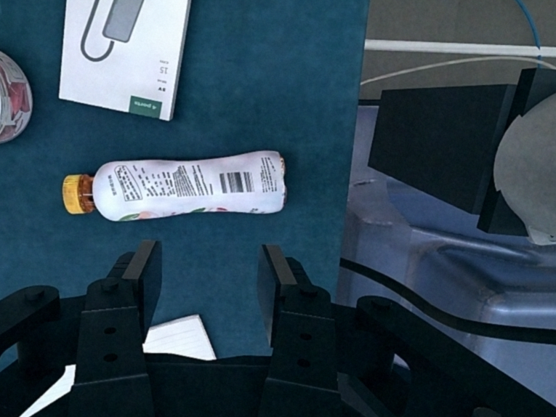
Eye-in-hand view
Let me know the depth of the white bottle at x=246, y=189.
~37.9 centimetres.
What's the difference between how far the white usb hub box at x=118, y=54 is and how far the spot at x=66, y=302 is from the camera?
~26.3 centimetres.
What is the distance between the camera and the spot at x=192, y=281?
~46.0 centimetres.
Please tell me the depth of the spot at x=303, y=110 as seen from the camera.
~42.7 centimetres.
What's the range from the camera to the spot at x=260, y=325?
~48.7 centimetres.
